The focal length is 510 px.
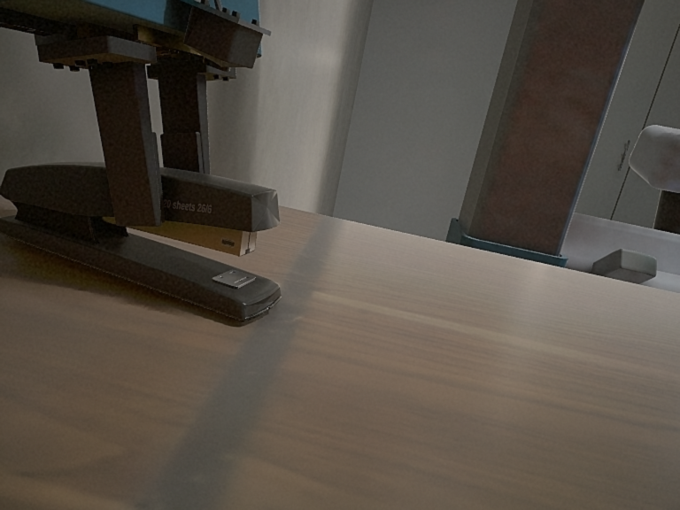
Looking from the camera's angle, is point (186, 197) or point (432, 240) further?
point (432, 240)

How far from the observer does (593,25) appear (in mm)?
595

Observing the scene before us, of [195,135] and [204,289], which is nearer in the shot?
[204,289]

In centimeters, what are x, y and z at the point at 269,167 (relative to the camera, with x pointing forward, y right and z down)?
(116.5, -16.1, -19.9)

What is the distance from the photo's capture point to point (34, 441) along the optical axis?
0.14 metres

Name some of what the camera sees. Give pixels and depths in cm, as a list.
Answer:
- black stapler (202, 215): 22.9 cm

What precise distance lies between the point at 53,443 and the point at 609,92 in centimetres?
66.9

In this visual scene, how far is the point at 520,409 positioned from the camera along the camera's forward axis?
20.8cm

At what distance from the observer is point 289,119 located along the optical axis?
1.26 metres

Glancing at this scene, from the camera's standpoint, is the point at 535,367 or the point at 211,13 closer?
the point at 211,13

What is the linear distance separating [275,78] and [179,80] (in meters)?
0.84

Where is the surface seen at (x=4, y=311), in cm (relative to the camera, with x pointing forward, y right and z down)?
(20.1, -13.2, 2.2)

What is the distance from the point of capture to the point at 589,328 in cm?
32.7

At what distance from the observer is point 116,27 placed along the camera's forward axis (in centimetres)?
21.1

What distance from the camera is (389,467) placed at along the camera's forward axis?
15.7 cm

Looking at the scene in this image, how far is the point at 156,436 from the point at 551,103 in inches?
24.13

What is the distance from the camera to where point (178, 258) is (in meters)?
0.26

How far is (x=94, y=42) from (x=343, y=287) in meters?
0.18
